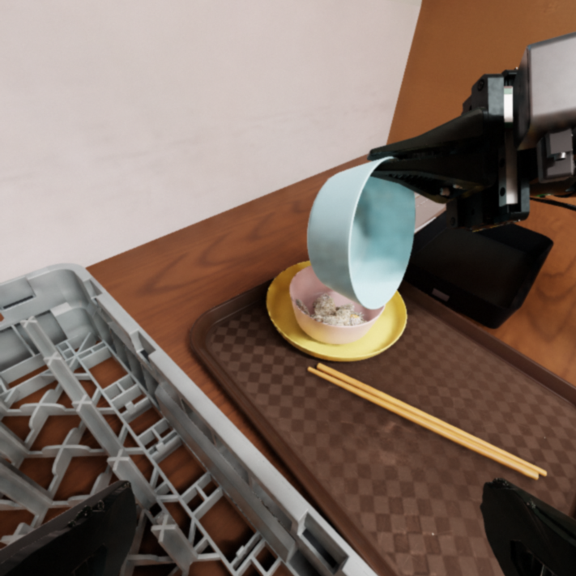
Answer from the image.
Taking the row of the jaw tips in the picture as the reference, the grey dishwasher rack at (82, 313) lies above it.
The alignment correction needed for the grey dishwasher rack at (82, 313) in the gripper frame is 24.9 cm to the left and 3.3 cm down.
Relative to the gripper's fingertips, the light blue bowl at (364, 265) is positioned 5.1 cm to the right, 2.3 cm up and 24.4 cm forward.
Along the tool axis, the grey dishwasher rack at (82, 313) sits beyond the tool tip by 26.5 cm.
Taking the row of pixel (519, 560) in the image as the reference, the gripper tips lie above it.
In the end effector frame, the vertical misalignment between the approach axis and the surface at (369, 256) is 3.1 cm up.
